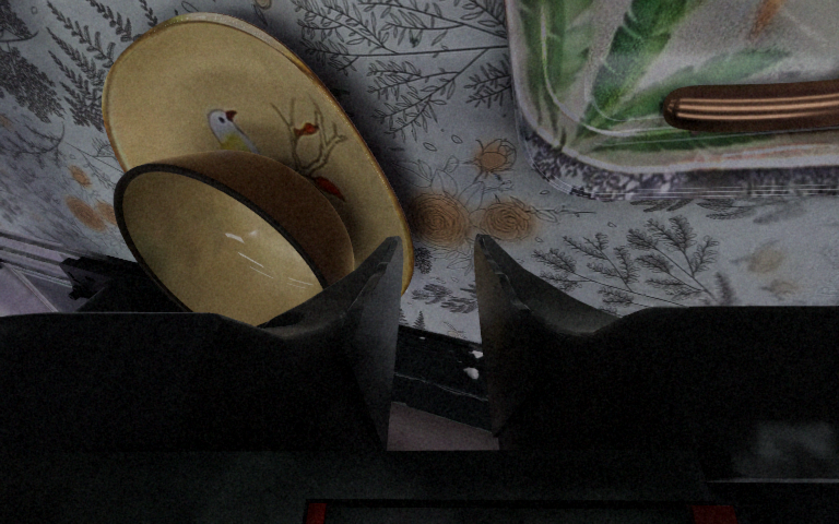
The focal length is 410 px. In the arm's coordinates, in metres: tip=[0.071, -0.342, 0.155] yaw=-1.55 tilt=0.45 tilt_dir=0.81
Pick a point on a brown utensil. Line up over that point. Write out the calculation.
Brown utensil: pixel (692, 111)
Spot straight below the gripper: (487, 131)
Gap right in the image ~ 0.077 m
Gap up in the image ~ 0.021 m
Image right, in the arm's axes = (cos(yaw), sin(yaw)) = (cos(-1.55), sin(-1.55)) = (0.021, -1.000)
Image up, in the arm's axes = (-sin(yaw), cos(yaw)) = (1.000, 0.021)
Move = gap right * image right + gap up * image up = 0.077 * (0.021, -1.000) + 0.021 * (1.000, 0.021) = (0.023, -0.077) m
New position = tip + move = (0.071, -0.342) + (0.023, -0.077) = (0.094, -0.419) m
Distance to move = sqrt(0.023**2 + (-0.077)**2) = 0.080 m
Lined up before moving (within 0.02 m)? 0.080 >= 0.02, so no
